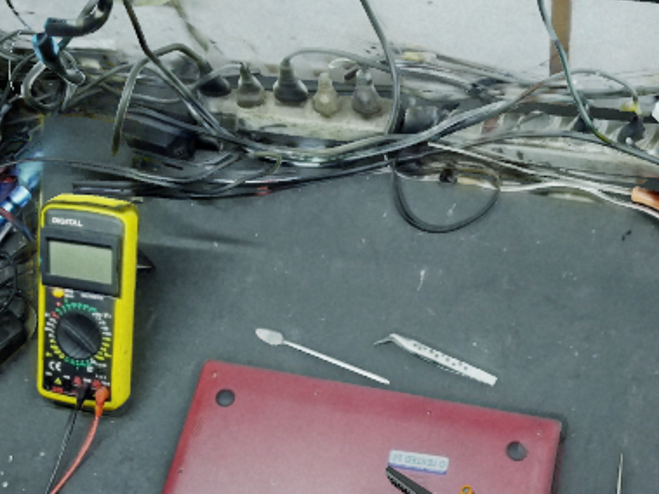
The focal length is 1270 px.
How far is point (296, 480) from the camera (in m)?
1.139
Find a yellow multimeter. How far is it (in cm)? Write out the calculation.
Pixel: (99, 374)
Edges: (91, 406), (96, 196)
Apparent size = √((96 - 91)² + (406 - 196)²) = 210 px
True size ≈ 20.3 cm
Distance from the camera = focal length · true size / apparent size = 1270 · 20.3 / 210 = 122.8 cm
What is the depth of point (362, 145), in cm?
129.7
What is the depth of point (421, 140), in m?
1.266
